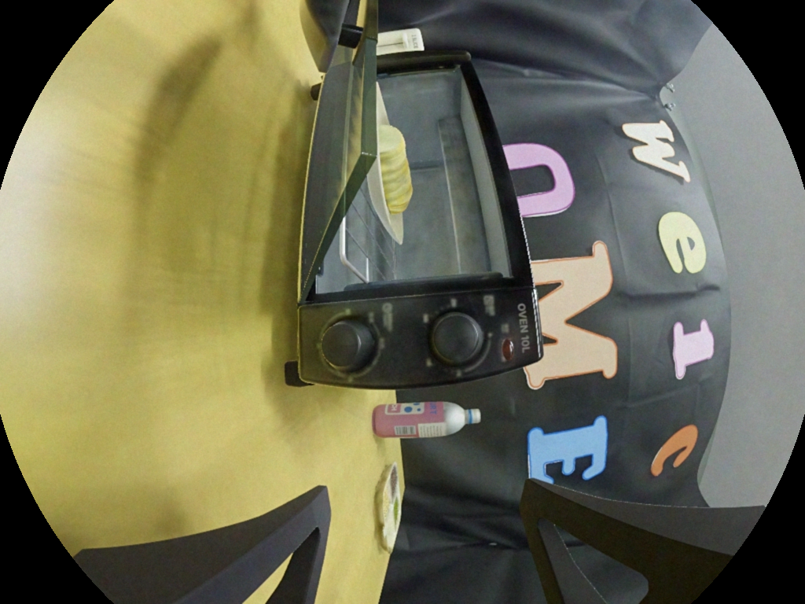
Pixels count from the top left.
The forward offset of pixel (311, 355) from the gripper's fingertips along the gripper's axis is 12.4 centimeters.
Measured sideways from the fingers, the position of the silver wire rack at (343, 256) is 4.2 centimeters left.
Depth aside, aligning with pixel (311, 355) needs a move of 7.4 centimeters left and 2.1 centimeters up.
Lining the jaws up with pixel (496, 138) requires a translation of 7.8 centimeters right and 20.9 centimeters up.
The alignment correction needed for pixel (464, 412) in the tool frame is 10.4 centimeters right and 15.0 centimeters down.
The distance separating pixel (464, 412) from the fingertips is 44.3 centimeters.
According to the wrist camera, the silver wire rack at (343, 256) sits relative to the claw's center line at 8.8 centimeters up.
